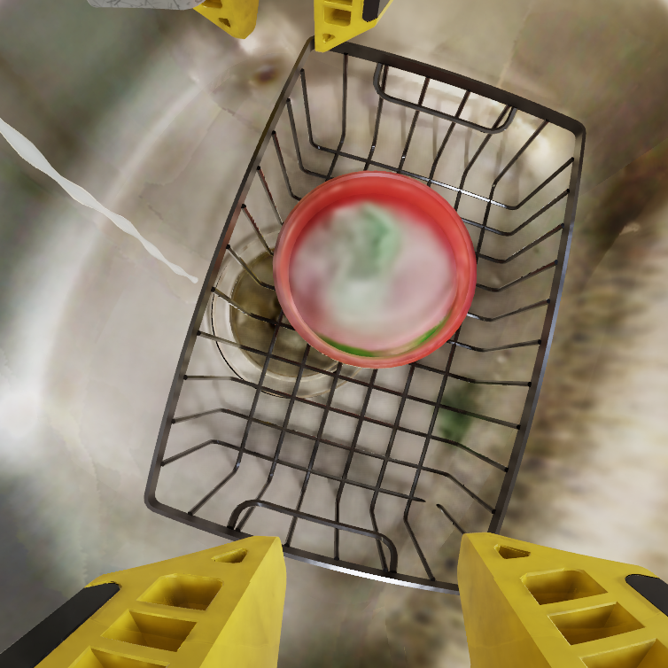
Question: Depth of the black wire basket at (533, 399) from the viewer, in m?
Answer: roughly 0.207 m

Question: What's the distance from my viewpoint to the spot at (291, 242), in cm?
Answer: roughly 27.3 cm

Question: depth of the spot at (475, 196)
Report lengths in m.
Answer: roughly 0.308 m

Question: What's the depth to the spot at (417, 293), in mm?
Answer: roughly 276 mm

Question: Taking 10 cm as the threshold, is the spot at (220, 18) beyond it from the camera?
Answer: yes

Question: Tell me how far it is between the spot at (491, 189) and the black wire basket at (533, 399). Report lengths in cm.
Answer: roughly 16.9 cm

